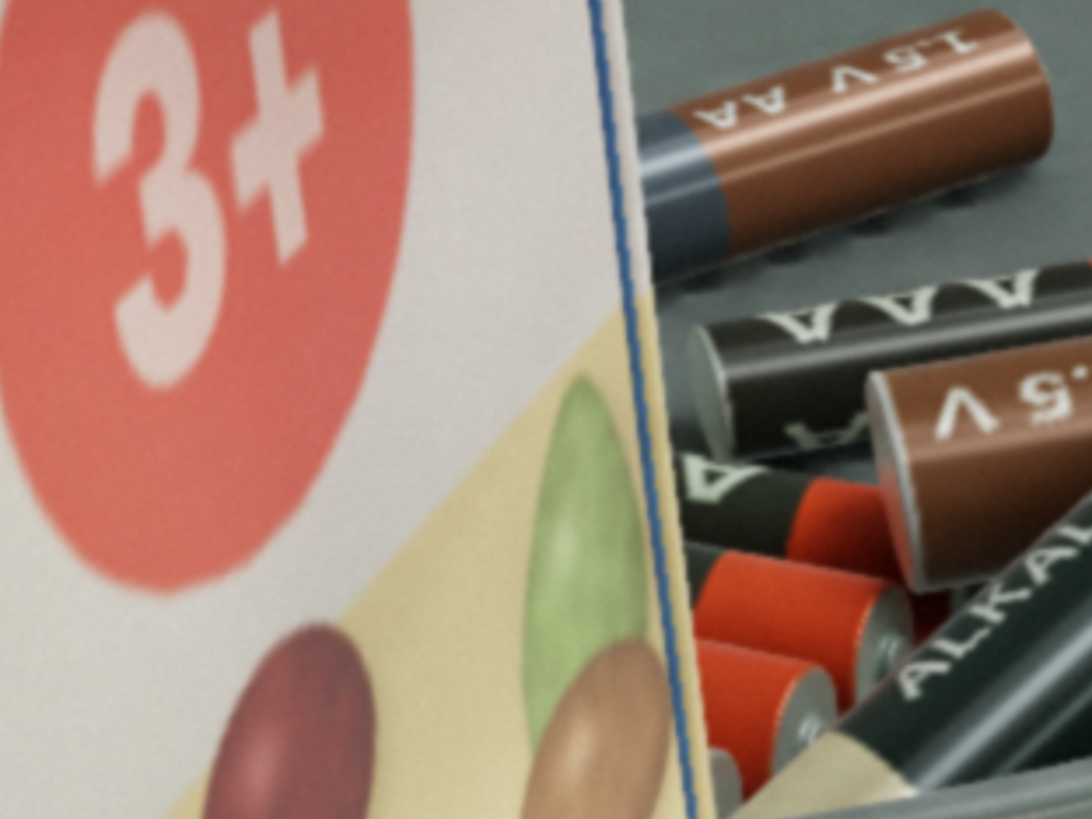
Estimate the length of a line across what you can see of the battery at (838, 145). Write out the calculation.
True size ≈ 1.4 cm
Edge pixels: (812, 60), (862, 219)
Size in pixels = √((862 - 812)² + (219 - 60)²) = 167 px
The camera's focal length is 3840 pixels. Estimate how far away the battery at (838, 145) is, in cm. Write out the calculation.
Depth = focal length · true size / size in pixels = 3840 · 1.4 / 167 = 32.2 cm
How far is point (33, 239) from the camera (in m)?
0.103
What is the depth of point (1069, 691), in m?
0.223
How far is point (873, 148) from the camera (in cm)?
31.4
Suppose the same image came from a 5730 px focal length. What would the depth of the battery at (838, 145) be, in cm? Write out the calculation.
Depth = focal length · true size / size in pixels = 5730 · 1.4 / 167 = 48.0 cm
